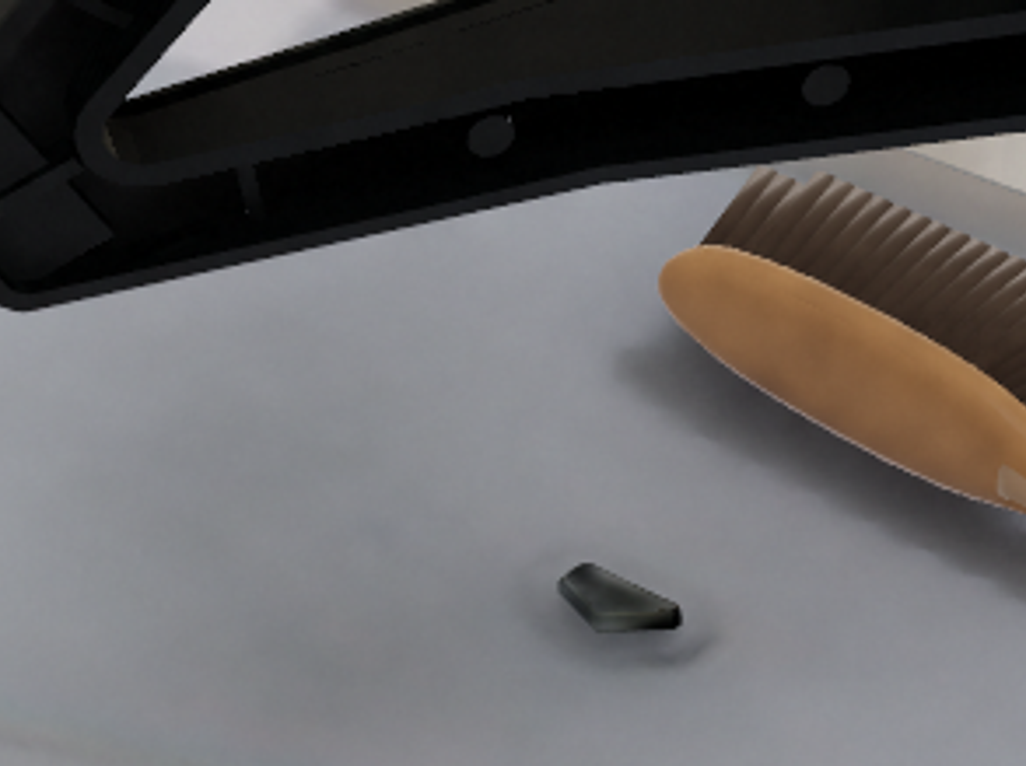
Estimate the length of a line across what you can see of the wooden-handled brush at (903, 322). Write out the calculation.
Real span ≈ 1.8 cm
Opposite edges: (851, 443), (945, 227)
Apparent span = √((945 − 851)² + (443 − 227)²) = 236 px
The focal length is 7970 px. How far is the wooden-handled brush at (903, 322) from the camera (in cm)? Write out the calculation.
Depth = focal length × real span / apparent span = 7970 × 1.8 / 236 = 60.8 cm
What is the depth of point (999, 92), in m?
0.441
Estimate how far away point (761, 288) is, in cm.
57.4
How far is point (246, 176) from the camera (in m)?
0.450
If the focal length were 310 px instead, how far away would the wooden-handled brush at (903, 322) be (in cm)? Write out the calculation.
Depth = focal length × real span / apparent span = 310 × 1.8 / 236 = 2.4 cm
